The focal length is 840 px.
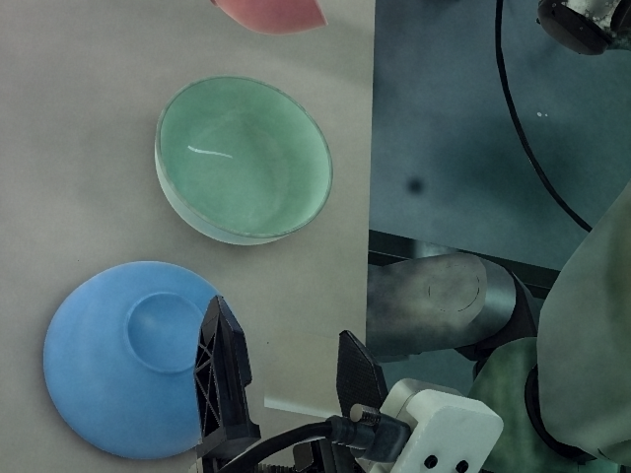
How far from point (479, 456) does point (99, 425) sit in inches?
10.37

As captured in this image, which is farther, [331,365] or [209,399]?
[331,365]

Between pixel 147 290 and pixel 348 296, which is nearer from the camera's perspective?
pixel 147 290

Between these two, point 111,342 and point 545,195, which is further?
point 545,195

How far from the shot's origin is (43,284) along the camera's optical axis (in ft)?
1.843

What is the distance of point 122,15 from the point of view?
0.680 meters

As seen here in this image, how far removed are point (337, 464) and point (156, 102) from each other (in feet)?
1.277

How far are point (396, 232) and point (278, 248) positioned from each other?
3.480 feet

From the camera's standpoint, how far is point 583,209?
6.350 ft

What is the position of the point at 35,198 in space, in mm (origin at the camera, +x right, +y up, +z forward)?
(-194, 26, 585)

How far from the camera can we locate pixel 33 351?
541 millimetres

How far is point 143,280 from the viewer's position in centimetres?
53.6

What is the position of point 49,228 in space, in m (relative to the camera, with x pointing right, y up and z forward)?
(-0.183, 0.006, 0.580)

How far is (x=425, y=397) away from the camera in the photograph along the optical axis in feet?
1.056

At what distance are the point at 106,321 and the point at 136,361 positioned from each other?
0.102 feet

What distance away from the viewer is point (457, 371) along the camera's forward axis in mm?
1609

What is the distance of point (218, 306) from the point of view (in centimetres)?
39.1
